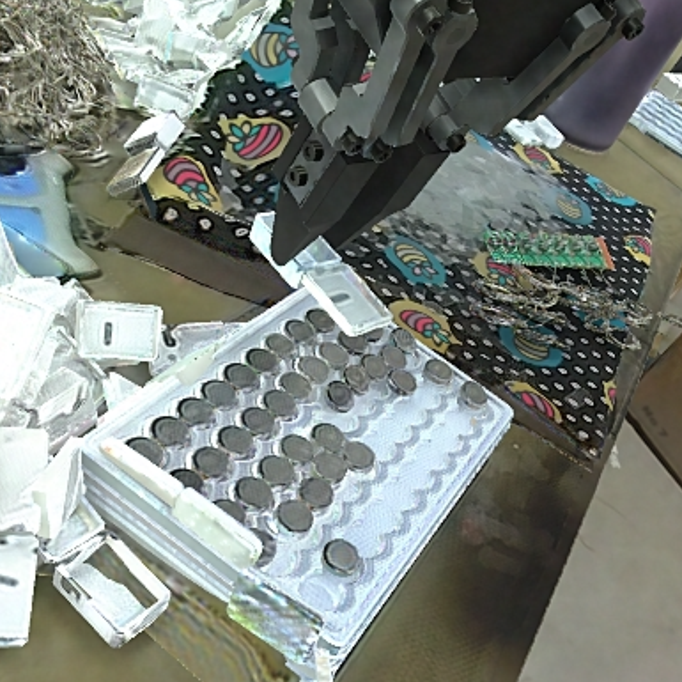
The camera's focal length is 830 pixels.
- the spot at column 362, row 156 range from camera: 22.3 centimetres
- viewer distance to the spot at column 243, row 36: 43.6 centimetres
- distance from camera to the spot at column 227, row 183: 38.7 centimetres
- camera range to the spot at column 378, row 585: 23.2 centimetres
